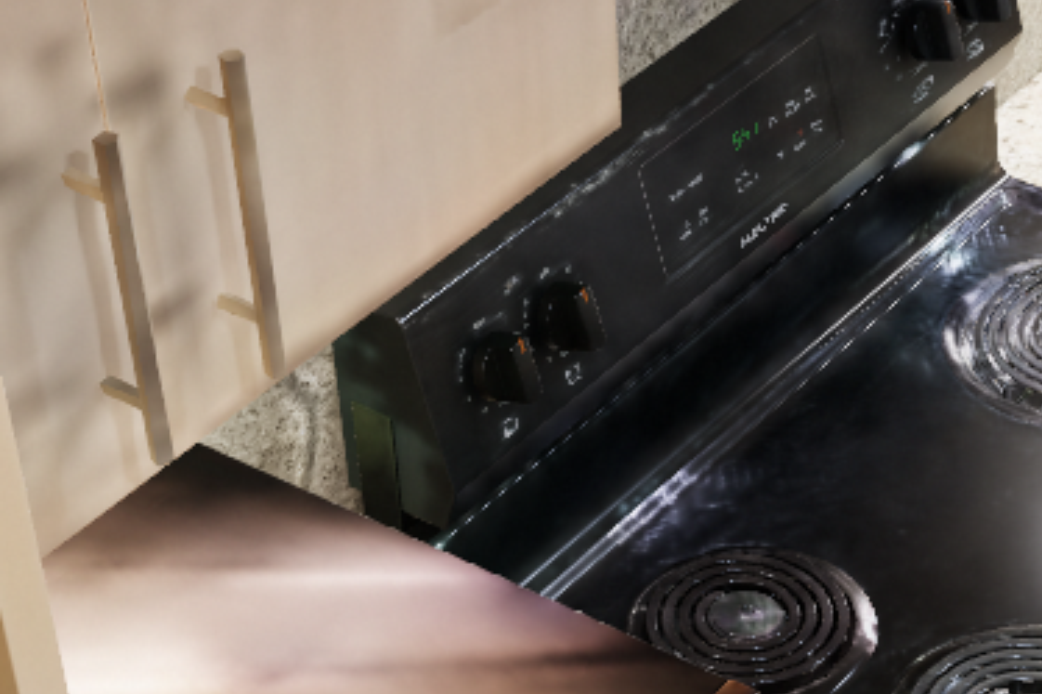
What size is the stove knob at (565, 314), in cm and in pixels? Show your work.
True size ≈ 4.3 cm
Opposite edges: (538, 314), (599, 314)
Apparent size = 599 - 538 = 61 px
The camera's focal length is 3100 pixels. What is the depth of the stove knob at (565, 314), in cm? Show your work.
Distance from the camera = focal length × true size / apparent size = 3100 × 4.3 / 61 = 218.5 cm
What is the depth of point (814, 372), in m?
2.514
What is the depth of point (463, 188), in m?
1.720
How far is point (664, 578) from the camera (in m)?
2.316
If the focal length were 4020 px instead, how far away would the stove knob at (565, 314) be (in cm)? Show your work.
Distance from the camera = focal length × true size / apparent size = 4020 × 4.3 / 61 = 283.4 cm
